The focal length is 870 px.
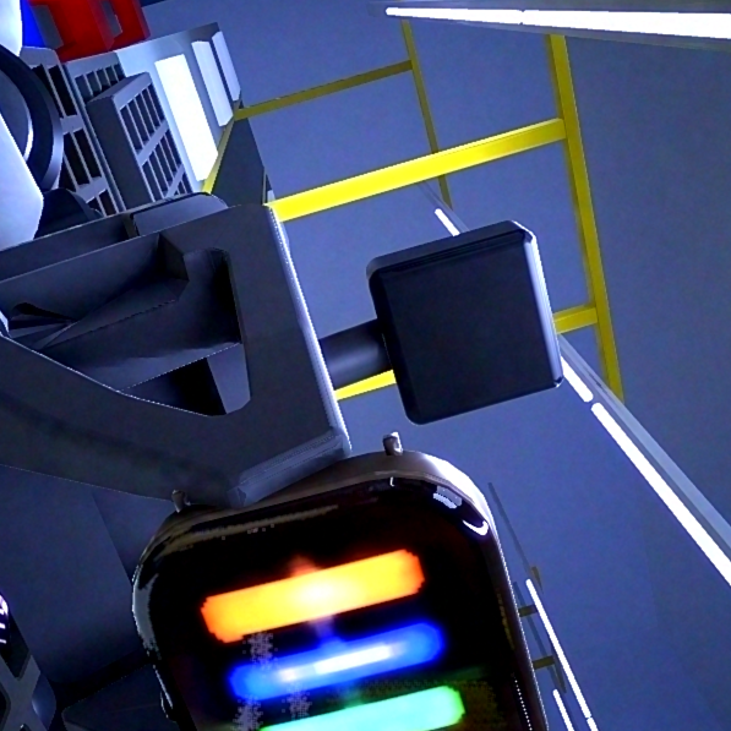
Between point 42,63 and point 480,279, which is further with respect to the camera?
point 42,63

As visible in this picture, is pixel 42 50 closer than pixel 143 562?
No

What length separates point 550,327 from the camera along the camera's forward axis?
0.213 meters

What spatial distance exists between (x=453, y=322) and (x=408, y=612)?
0.126 meters

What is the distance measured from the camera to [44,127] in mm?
271

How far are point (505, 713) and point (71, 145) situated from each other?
3.587ft

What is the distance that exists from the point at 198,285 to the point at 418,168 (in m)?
1.805

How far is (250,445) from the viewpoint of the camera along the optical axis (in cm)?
9.6

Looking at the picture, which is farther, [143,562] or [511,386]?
[511,386]

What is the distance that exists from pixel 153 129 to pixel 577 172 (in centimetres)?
95.4

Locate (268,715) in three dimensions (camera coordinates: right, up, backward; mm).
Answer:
(-11, -39, -96)

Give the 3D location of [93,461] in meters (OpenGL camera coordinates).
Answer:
(-0.033, -0.012, -0.106)

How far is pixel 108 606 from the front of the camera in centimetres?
16.1

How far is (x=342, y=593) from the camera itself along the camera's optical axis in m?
0.091

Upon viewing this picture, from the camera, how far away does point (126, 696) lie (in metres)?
0.156

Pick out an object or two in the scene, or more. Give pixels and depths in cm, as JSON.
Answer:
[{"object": "watch", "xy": [345, 683], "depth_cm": 9.4}, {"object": "tray", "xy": [135, 116], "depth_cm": 134.0}]

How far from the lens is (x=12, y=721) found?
1.747 feet

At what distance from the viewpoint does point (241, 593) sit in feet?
0.300
